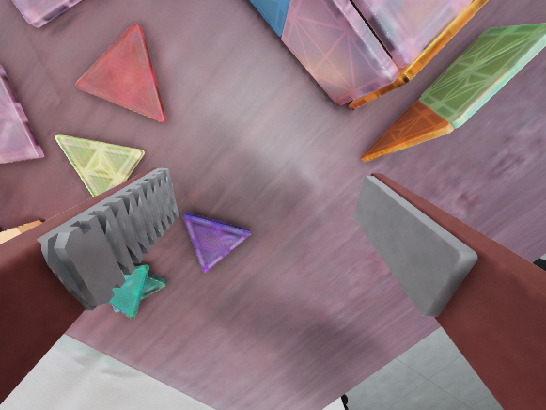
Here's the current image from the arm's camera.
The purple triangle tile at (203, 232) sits 19.8 cm from the camera.
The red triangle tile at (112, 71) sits 14.7 cm from the camera.
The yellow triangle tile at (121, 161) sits 16.9 cm from the camera.
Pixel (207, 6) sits 14.5 cm from the camera.
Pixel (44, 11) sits 13.1 cm from the camera.
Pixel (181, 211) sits 19.5 cm from the camera.
